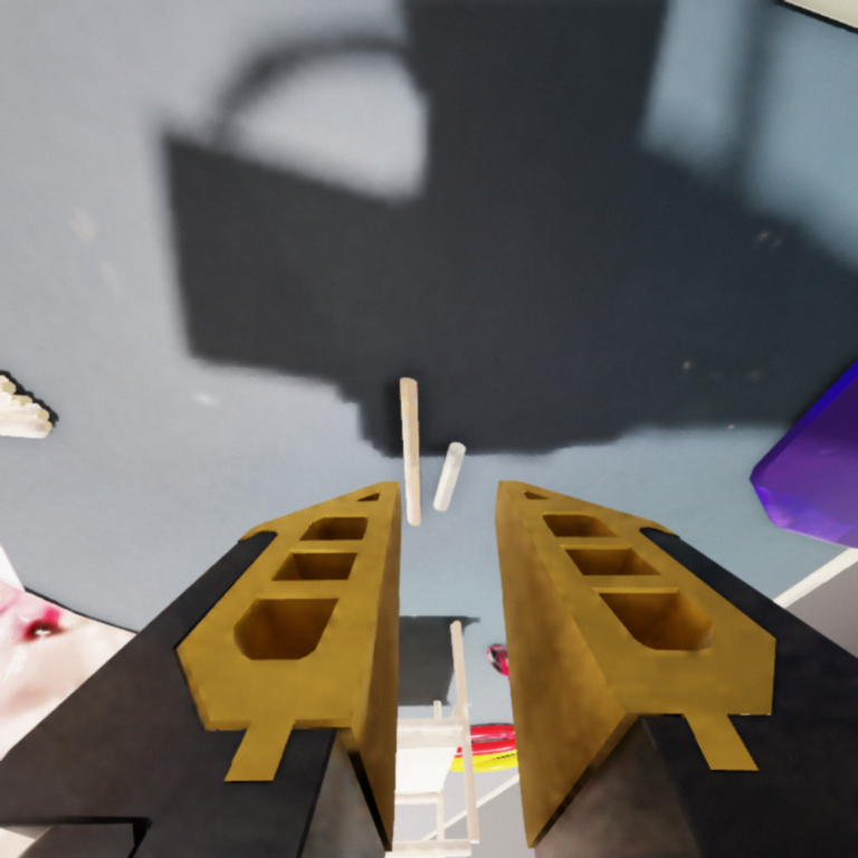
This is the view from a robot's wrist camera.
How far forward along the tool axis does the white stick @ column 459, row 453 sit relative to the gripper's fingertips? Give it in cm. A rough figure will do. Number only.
4
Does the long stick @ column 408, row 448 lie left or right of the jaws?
left
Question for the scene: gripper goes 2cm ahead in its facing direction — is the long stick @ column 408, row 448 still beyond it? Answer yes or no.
Yes
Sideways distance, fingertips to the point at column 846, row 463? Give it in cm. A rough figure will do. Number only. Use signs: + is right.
+18
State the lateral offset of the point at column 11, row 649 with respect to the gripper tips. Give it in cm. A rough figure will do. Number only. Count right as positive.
-22
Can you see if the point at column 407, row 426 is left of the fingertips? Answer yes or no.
Yes
